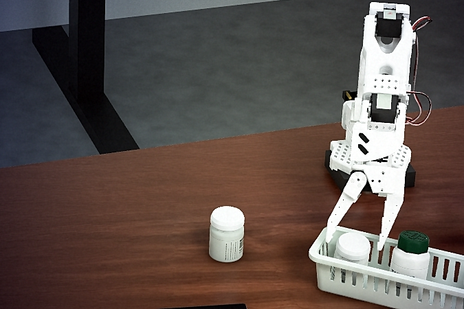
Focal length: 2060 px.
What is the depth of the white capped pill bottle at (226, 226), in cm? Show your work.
True span: about 6.9 cm
Edges: (225, 262), (227, 206)
Span in pixels = sqrt((227 - 225)^2 + (262 - 206)^2) = 56 px
Distance = focal length * true span / span in pixels = 2060 * 6.9 / 56 = 253.8 cm
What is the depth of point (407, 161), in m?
2.721
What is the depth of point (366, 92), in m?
2.493
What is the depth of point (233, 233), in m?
2.526
